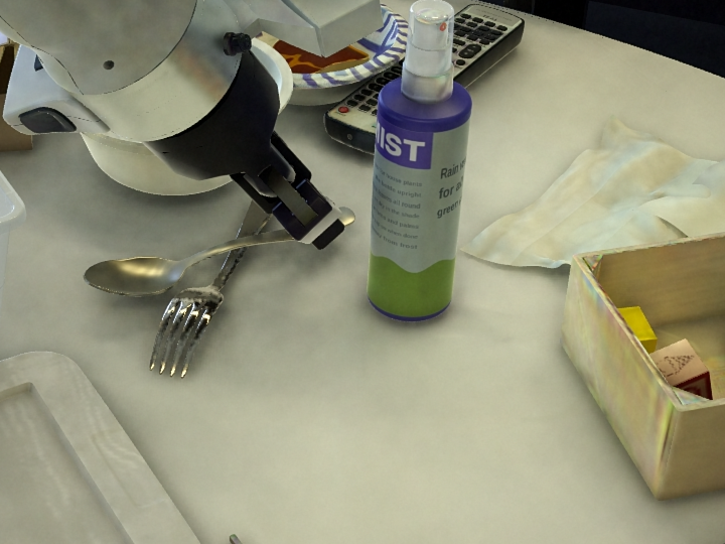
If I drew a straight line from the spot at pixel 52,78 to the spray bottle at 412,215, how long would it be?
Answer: 21.1 centimetres
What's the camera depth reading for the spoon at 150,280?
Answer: 85.7 centimetres
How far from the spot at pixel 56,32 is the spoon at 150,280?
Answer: 23.1 centimetres
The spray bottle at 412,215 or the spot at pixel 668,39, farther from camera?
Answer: the spot at pixel 668,39
